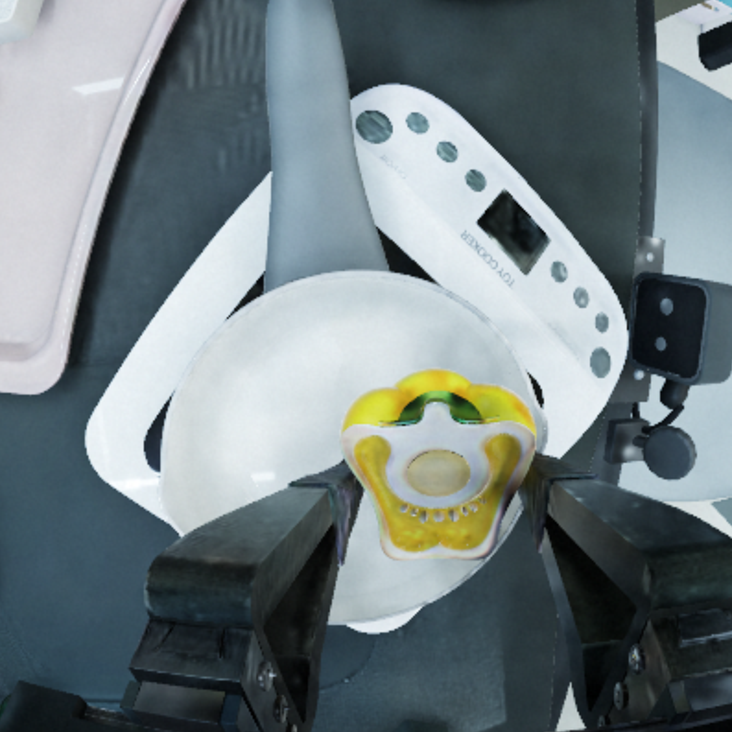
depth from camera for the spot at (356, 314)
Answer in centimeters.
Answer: 16.3 cm
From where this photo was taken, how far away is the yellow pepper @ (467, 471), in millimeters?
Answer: 123 mm
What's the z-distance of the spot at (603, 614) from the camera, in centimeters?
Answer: 9.5 cm
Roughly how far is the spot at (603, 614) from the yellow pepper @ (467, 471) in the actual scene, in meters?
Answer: 0.049 m
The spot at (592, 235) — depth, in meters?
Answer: 0.211 m
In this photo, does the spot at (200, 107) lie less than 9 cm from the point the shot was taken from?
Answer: no
